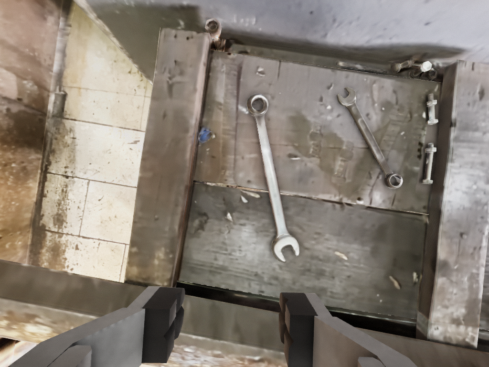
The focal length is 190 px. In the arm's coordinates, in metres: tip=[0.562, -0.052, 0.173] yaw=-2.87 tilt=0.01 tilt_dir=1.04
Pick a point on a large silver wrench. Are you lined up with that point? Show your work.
Large silver wrench: at (276, 204)
Going straight down, the gripper lands at: (240, 222)
Gap right in the image ≈ 0.052 m
Gap up in the image ≈ 0.029 m
Image right, in the arm's axes = (cos(yaw), sin(yaw)) = (cos(-2.87), sin(-2.87)) = (-0.963, -0.268)
Image up, in the arm's axes = (-sin(yaw), cos(yaw)) = (0.268, -0.963)
Move = gap right × image right + gap up × image up = 0.052 × (-0.963, -0.268) + 0.029 × (0.268, -0.963) = (-0.042, -0.042) m
Goal = tip + move = (0.562, -0.052) + (-0.042, -0.042) = (0.520, -0.094) m
Distance to move = √((-0.042)² + (-0.042)²) = 0.059 m
Lined up (within 0.02 m)? 0.059 ≥ 0.02, so no
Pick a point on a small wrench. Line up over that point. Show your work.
Small wrench: at (352, 98)
Going straight down, the gripper lands at: (240, 222)
Gap right in the image ≈ 0.159 m
Gap up in the image ≈ 0.194 m
Image right, in the arm's axes = (cos(yaw), sin(yaw)) = (cos(-2.87), sin(-2.87)) = (-0.963, -0.268)
Image up, in the arm's axes = (-sin(yaw), cos(yaw)) = (0.268, -0.963)
Move = gap right × image right + gap up × image up = 0.159 × (-0.963, -0.268) + 0.194 × (0.268, -0.963) = (-0.101, -0.229) m
Goal = tip + move = (0.562, -0.052) + (-0.101, -0.229) = (0.461, -0.281) m
Distance to move = √((-0.101)² + (-0.229)²) = 0.250 m
Already lined up (within 0.02 m)? 0.250 ≥ 0.02, so no
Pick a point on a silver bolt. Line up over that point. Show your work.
Silver bolt: at (428, 104)
Going straight down, the gripper lands at: (240, 222)
Gap right in the image ≈ 0.270 m
Gap up in the image ≈ 0.188 m
Image right, in the arm's axes = (cos(yaw), sin(yaw)) = (cos(-2.87), sin(-2.87)) = (-0.963, -0.268)
Image up, in the arm's axes = (-sin(yaw), cos(yaw)) = (0.268, -0.963)
Move = gap right × image right + gap up × image up = 0.270 × (-0.963, -0.268) + 0.188 × (0.268, -0.963) = (-0.210, -0.253) m
Goal = tip + move = (0.562, -0.052) + (-0.210, -0.253) = (0.352, -0.305) m
Distance to move = √((-0.210)² + (-0.253)²) = 0.329 m
Already lined up (within 0.02 m)? 0.329 ≥ 0.02, so no
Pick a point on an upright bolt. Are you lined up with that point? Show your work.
Upright bolt: at (427, 67)
Going straight down, the gripper lands at: (240, 222)
Gap right in the image ≈ 0.270 m
Gap up in the image ≈ 0.247 m
Image right, in the arm's axes = (cos(yaw), sin(yaw)) = (cos(-2.87), sin(-2.87)) = (-0.963, -0.268)
Image up, in the arm's axes = (-sin(yaw), cos(yaw)) = (0.268, -0.963)
Move = gap right × image right + gap up × image up = 0.270 × (-0.963, -0.268) + 0.247 × (0.268, -0.963) = (-0.194, -0.310) m
Goal = tip + move = (0.562, -0.052) + (-0.194, -0.310) = (0.368, -0.362) m
Distance to move = √((-0.194)² + (-0.310)²) = 0.366 m
Lined up (within 0.02 m)? 0.366 ≥ 0.02, so no
